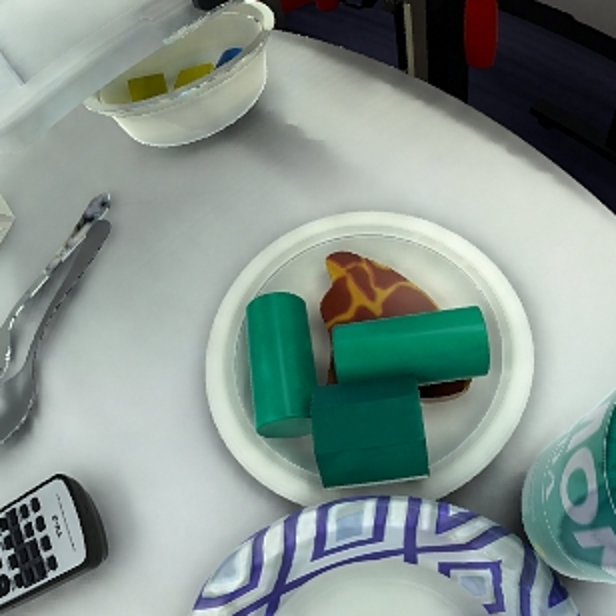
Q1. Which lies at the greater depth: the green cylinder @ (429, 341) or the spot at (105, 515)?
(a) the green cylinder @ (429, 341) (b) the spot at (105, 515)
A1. (b)

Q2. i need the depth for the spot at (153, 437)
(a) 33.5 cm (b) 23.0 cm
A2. (b)

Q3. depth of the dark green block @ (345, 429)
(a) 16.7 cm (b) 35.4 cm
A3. (a)

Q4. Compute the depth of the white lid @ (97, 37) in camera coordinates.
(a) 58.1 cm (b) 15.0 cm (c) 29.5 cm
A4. (b)

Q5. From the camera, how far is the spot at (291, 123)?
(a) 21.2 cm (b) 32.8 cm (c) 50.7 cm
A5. (b)

